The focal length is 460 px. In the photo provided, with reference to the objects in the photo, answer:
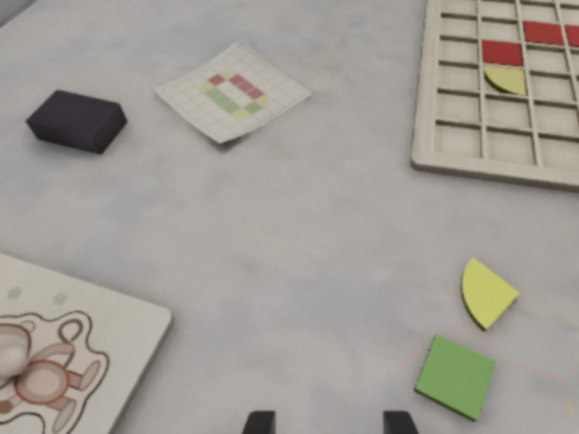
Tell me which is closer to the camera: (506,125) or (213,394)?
(213,394)

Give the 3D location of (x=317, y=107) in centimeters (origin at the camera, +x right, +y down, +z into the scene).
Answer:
(1.8, -6.9, 28.5)

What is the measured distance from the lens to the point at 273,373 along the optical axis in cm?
19.2

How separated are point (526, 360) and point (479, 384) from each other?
26 mm

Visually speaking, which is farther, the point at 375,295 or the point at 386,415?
the point at 375,295

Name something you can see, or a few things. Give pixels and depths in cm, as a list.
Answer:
- paper pattern card [226,102]: 29.1 cm
- dark gray small block [69,110]: 27.1 cm

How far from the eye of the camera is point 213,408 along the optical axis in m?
0.185

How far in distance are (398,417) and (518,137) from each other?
7.57 inches

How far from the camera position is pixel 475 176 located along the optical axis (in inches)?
9.56

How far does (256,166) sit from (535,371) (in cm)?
16.9

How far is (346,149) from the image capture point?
0.263 metres

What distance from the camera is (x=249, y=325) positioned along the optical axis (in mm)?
205

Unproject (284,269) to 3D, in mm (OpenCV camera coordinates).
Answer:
(-2, 25, 220)

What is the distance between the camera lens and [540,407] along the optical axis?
6.95 inches

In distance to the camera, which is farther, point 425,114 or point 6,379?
point 425,114

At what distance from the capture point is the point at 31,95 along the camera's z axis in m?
0.304

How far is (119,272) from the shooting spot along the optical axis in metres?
0.224

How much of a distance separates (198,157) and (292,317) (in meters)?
0.112
